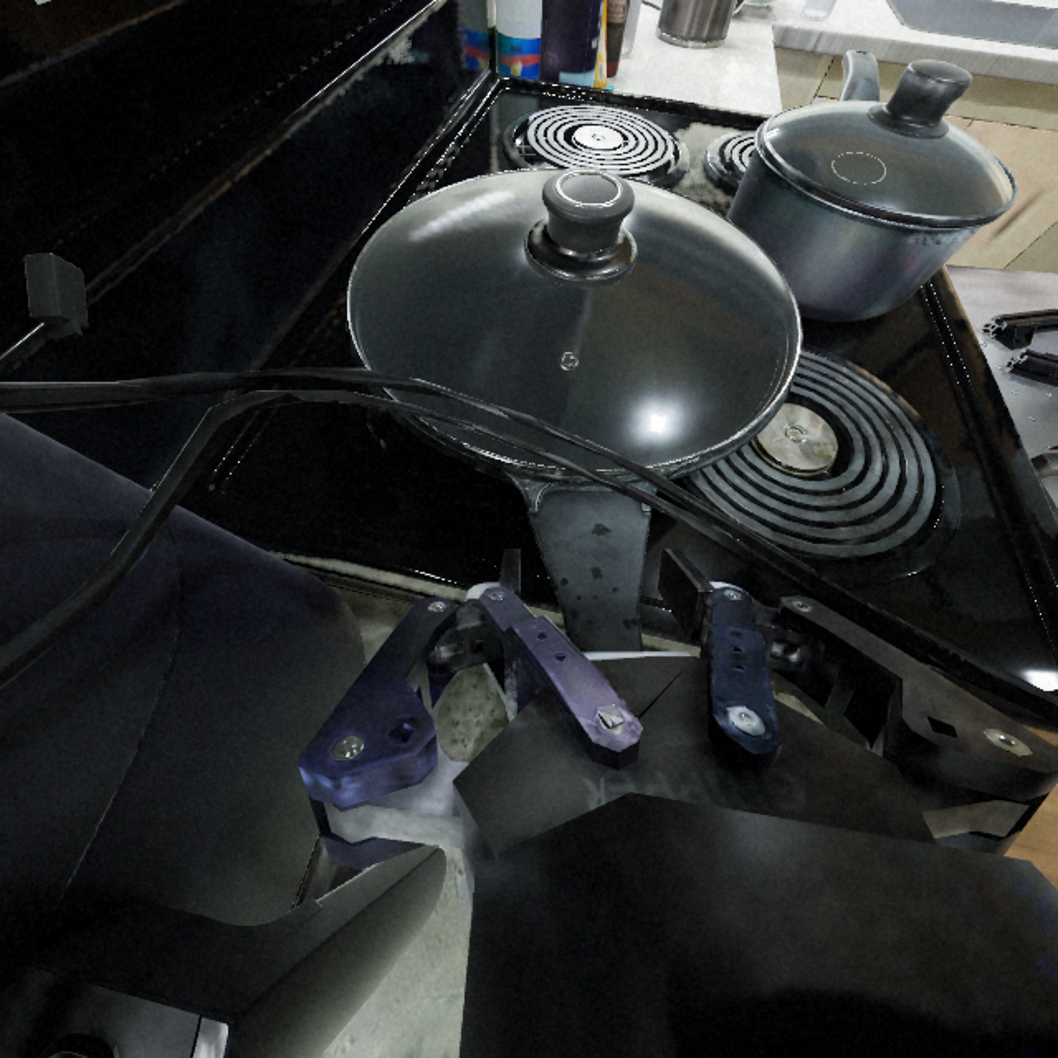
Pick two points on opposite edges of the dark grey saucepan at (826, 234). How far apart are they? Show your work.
Physical size ≈ 16.9 cm
Edge pixels: (734, 197), (930, 276)
Apparent size = √((930 − 734)² + (276 − 197)²) = 211 px
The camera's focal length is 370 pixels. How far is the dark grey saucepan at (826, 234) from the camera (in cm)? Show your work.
Distance from the camera = focal length × physical size ÷ apparent size = 370 × 16.9 ÷ 211 = 29.6 cm
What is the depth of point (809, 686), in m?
0.112
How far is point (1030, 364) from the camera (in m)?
0.425
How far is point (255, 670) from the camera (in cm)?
13.4
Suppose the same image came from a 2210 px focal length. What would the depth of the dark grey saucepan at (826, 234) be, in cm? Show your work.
Distance from the camera = focal length × physical size ÷ apparent size = 2210 × 16.9 ÷ 211 = 177.0 cm
